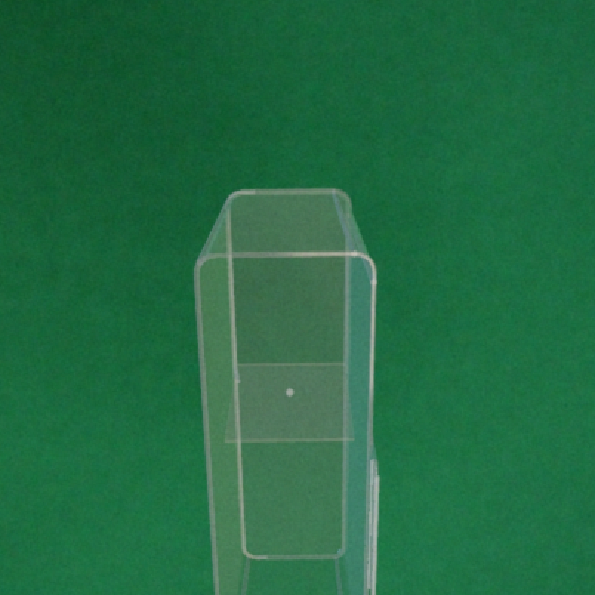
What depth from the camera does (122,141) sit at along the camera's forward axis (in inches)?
10.36

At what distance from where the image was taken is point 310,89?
0.258m

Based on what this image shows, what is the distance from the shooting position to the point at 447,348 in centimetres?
28.9

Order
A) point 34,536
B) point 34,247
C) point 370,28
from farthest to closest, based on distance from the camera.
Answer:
point 34,536 > point 34,247 > point 370,28

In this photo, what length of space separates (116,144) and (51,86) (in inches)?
1.00

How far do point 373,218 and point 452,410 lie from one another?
77 millimetres

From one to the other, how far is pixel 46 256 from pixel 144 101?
0.203 ft

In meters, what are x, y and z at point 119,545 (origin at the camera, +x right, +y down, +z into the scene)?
(-0.069, 0.096, 0.319)

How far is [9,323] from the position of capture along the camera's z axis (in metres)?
0.286

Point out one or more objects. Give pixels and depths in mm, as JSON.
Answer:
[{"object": "clear plastic organizer", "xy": [286, 416], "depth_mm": 253}]

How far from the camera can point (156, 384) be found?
294mm

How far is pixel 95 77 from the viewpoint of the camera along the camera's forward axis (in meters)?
0.256

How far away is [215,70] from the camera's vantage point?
25.5 cm

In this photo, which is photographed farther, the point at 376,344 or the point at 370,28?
the point at 376,344

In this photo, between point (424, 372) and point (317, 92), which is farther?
point (424, 372)

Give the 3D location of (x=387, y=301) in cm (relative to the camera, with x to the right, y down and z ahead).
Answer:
(3.0, 0.1, 28.3)

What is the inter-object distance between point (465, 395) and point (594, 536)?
8.2 cm

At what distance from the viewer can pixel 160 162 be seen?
0.871 ft
